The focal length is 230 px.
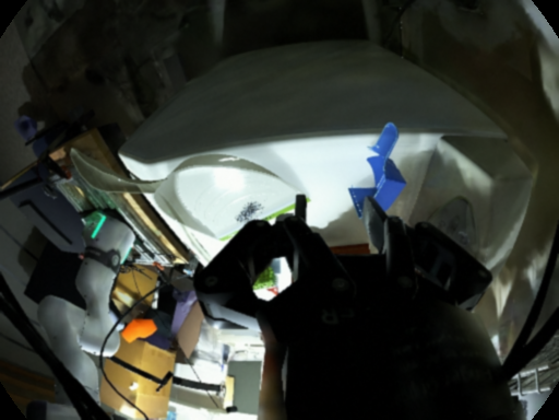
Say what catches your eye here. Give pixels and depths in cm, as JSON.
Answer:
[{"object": "blue scoop", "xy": [388, 191], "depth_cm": 24.4}, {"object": "clear plastic dustpan", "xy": [194, 199], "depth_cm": 34.9}]

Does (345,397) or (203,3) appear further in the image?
(203,3)

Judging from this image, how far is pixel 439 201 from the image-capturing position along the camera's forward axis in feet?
0.880

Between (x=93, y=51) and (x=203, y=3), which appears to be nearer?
(x=203, y=3)

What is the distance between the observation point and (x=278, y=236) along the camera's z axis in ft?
0.402

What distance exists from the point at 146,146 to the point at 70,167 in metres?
0.328

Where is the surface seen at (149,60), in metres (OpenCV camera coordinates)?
(-0.691, -0.789, 0.872)

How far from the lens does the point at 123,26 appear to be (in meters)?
0.695

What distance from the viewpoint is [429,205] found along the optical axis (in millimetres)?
291

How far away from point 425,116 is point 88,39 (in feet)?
5.276

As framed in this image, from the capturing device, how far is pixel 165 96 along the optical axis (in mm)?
1047

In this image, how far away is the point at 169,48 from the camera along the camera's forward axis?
2.749ft

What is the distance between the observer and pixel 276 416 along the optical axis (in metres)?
0.038

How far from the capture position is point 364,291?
0.078m

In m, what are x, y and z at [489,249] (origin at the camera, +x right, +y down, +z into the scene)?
(0.269, 0.051, 0.197)

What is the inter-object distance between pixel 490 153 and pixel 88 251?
0.867m

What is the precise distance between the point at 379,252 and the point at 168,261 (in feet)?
2.599
